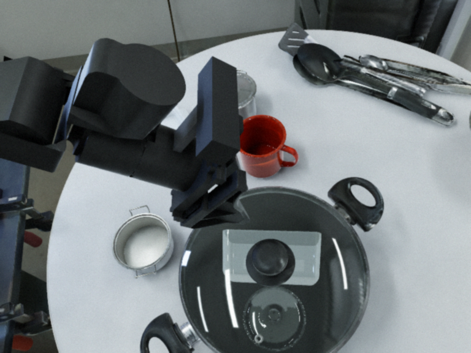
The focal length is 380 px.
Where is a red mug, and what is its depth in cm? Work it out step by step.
Position in the image: (260, 147)
Edges: (250, 116), (275, 172)
Apparent size = sqrt((275 - 250)**2 + (172 - 116)**2) = 61 px
Real size ~ 11.1 cm
Depth = focal length * real size / apparent size = 380 * 11.1 / 61 = 69.1 cm
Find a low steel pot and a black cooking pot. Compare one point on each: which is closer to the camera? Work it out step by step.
Low steel pot: at (151, 236), depth ~ 66.8 cm
Black cooking pot: at (352, 210), depth ~ 53.6 cm
Compare the depths: 53.6 < 66.8
Closer to the camera: black cooking pot
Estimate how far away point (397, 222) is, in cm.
63.0
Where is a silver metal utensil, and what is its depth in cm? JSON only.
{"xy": [365, 60], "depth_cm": 80.1}
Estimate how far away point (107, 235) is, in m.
0.68
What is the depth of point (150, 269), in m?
0.62
